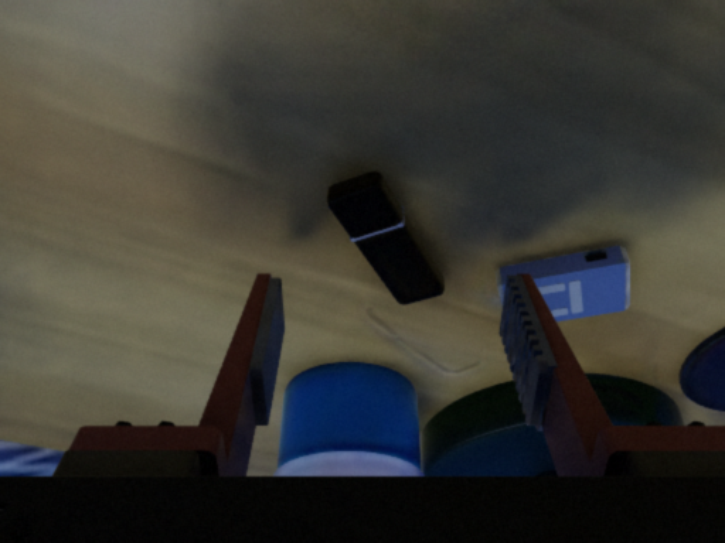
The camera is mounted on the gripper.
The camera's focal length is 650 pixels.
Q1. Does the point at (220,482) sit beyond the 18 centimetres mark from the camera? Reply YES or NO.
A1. NO

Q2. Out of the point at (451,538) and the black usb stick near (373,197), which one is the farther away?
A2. black usb stick near (373,197)

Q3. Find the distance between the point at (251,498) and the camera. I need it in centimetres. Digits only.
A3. 10.2

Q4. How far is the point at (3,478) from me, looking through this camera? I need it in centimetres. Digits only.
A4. 10.5

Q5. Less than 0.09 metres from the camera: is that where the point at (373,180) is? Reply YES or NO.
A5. NO

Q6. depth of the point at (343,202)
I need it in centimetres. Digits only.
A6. 19.2

